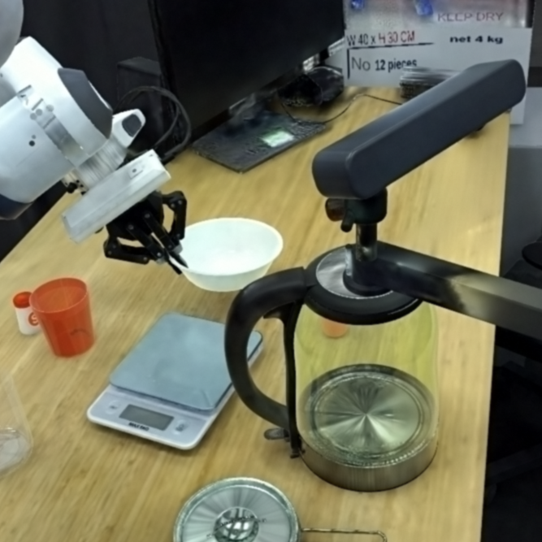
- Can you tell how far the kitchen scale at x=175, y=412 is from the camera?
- 36.5 inches.
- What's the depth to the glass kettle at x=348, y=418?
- 30.6 inches.
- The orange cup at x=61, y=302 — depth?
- 42.3 inches.
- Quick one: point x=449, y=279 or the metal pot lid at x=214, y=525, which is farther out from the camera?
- The metal pot lid at x=214, y=525.
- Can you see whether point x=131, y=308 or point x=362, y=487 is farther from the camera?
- Point x=131, y=308.
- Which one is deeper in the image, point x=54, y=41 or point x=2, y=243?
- Point x=2, y=243.
